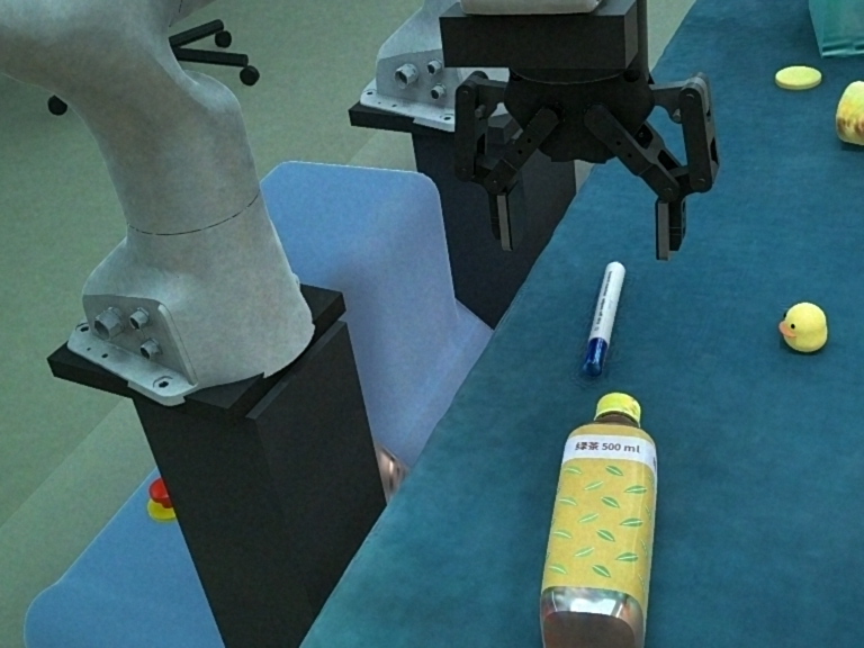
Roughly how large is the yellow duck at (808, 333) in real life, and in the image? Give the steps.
True span ≈ 3.8 cm
Edges: (793, 306), (817, 349)
Span in pixels = √((817 - 793)² + (349 - 306)²) = 49 px
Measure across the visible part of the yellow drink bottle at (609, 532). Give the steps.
True span ≈ 6.4 cm
Edges: (550, 527), (653, 536)
Span in pixels = √((653 - 550)² + (536 - 527)²) = 103 px
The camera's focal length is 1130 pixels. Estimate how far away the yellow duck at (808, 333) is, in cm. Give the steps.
Depth = focal length · true span / span in pixels = 1130 · 3.8 / 49 = 87.6 cm
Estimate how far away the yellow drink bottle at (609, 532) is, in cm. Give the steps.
Depth = focal length · true span / span in pixels = 1130 · 6.4 / 103 = 70.2 cm
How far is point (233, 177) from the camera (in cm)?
86.0
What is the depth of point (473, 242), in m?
1.373
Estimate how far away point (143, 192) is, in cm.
84.4
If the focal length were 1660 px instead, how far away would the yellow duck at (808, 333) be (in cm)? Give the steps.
Depth = focal length · true span / span in pixels = 1660 · 3.8 / 49 = 128.7 cm
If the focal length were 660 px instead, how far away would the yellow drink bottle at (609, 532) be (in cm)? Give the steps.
Depth = focal length · true span / span in pixels = 660 · 6.4 / 103 = 41.0 cm
